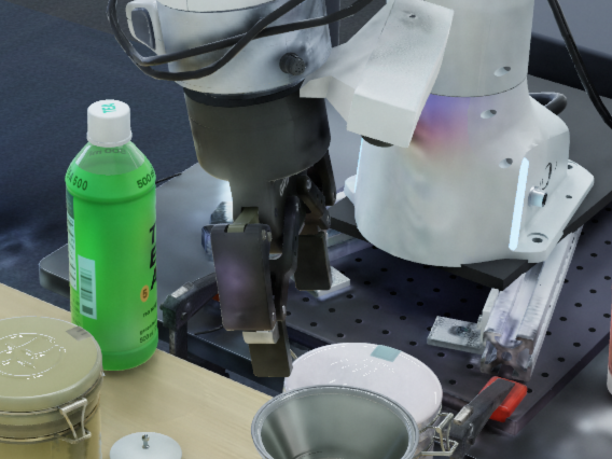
What's the distance from my viewpoint to the green tea bottle at (106, 223), in feet? Answer in JSON. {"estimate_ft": 4.3}
Guess how far pixel (531, 439) is from the lens. (Unit: feet) Answer in JSON. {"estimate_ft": 4.4}
How far away from the viewer does pixel (129, 430) sit, in feet? Answer in JSON. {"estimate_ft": 4.3}
depth of pixel (209, 264)
(Unit: feet) Answer in JSON. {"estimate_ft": 5.0}
Give me the range from the camera to pixel (203, 195). (Unit: feet) Answer in JSON. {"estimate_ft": 5.4}
If you measured straight from pixel (541, 140) to the green tea bottle at (106, 223) with a ruler, what would you get, in feet? Answer in JSON. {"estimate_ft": 1.2}
